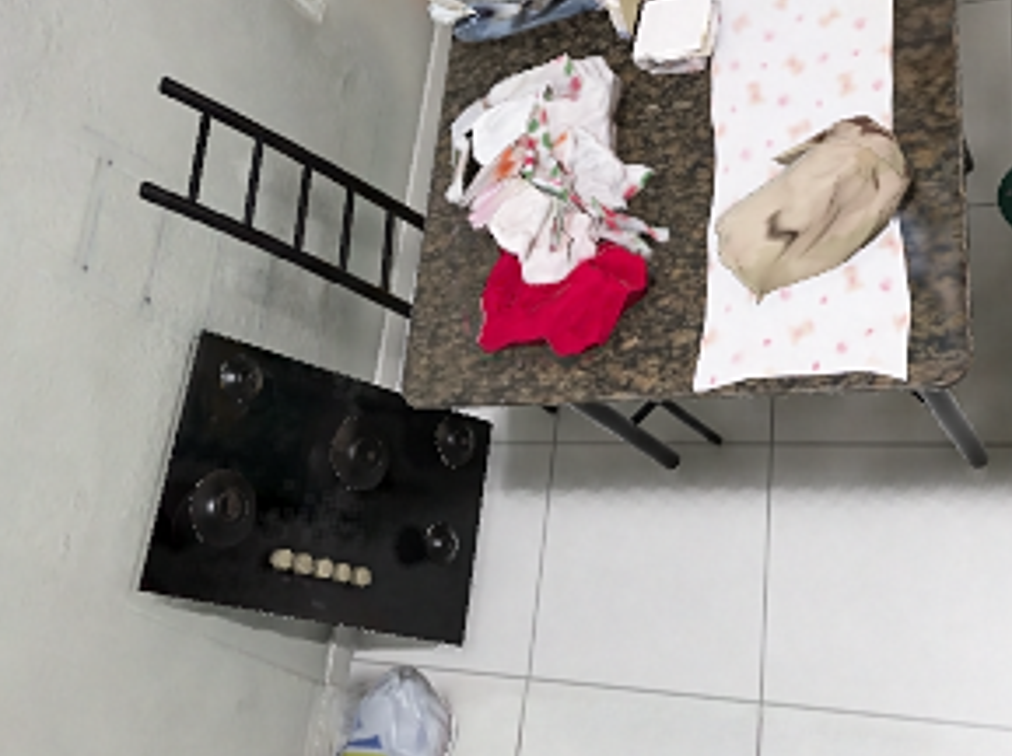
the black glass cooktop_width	0.45 m
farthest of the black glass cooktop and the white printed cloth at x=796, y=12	The black glass cooktop
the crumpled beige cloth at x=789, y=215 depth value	1.47 m
